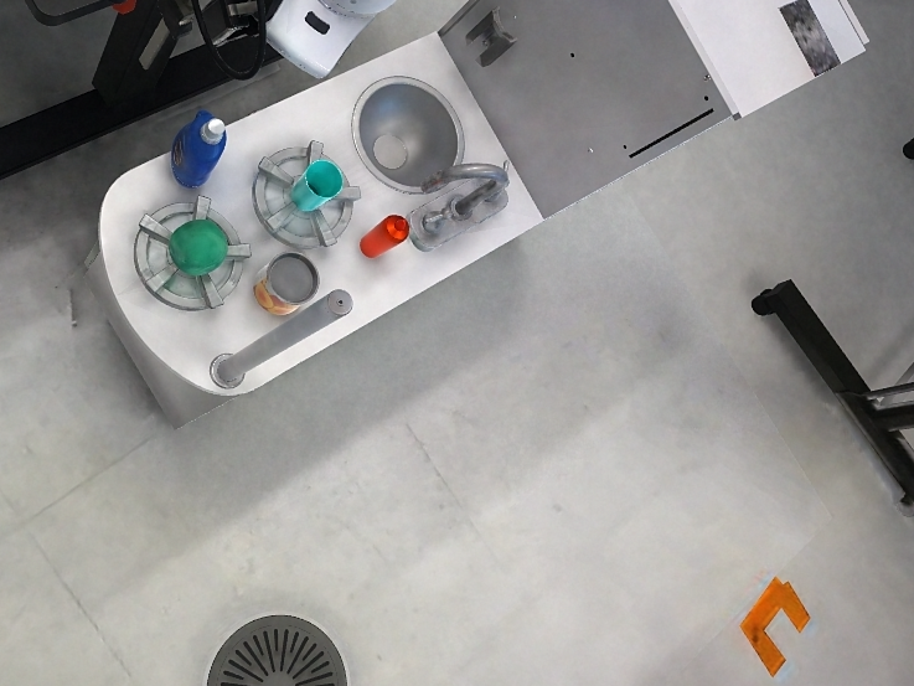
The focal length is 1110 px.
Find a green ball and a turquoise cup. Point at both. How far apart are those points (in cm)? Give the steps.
Green ball: pixel (191, 257), depth ≈ 126.0 cm
Turquoise cup: pixel (321, 176), depth ≈ 136.7 cm
Offset in the image plane ≈ 18.1 cm
Depth offset = 136.7 − 126.0 = 10.7 cm
Straight-line distance = √(offset in the image plane² + depth offset²) = √(18.1² + 10.7²) = 21.0 cm
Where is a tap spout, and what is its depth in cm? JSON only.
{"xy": [469, 170], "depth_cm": 131.4}
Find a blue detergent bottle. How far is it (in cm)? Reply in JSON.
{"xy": [187, 150], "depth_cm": 127.2}
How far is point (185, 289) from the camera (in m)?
1.310
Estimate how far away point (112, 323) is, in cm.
172.1
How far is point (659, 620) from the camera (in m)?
2.012
